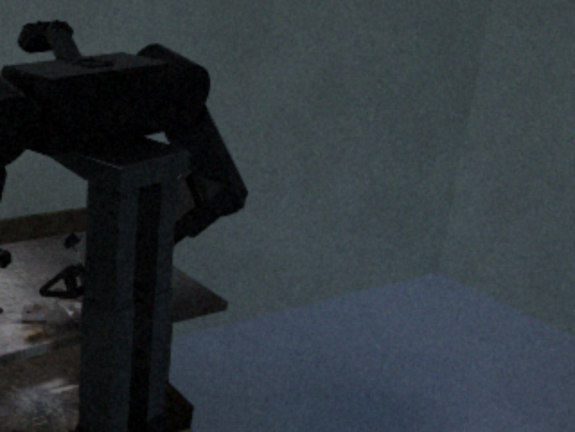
- the spot at (198,215) camera distance (meters): 1.85
- the spot at (146,96) camera distance (meters): 1.43
- the spot at (26,371) camera distance (meters): 1.96
- the spot at (144,179) camera distance (meters): 1.33
- the spot at (202,125) camera distance (meters): 1.61
- the spot at (72,279) camera distance (meters): 1.87
- depth to the spot at (114,225) (meters): 1.33
